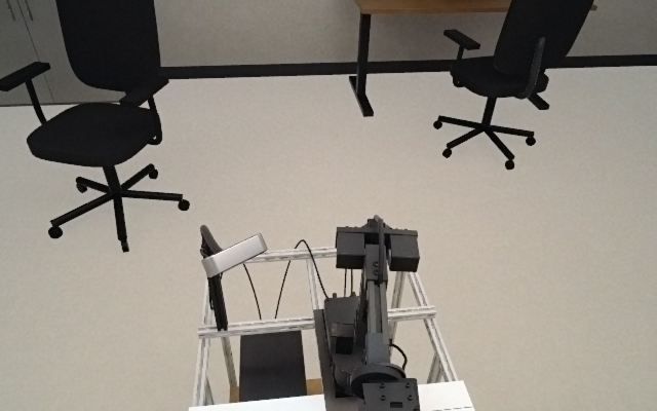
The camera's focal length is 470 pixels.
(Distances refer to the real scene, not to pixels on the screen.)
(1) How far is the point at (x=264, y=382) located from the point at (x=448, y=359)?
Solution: about 449 mm
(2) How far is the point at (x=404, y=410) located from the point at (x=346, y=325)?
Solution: about 388 mm
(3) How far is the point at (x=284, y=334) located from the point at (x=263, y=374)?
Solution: about 126 mm
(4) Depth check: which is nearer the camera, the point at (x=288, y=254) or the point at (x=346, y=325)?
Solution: the point at (x=346, y=325)
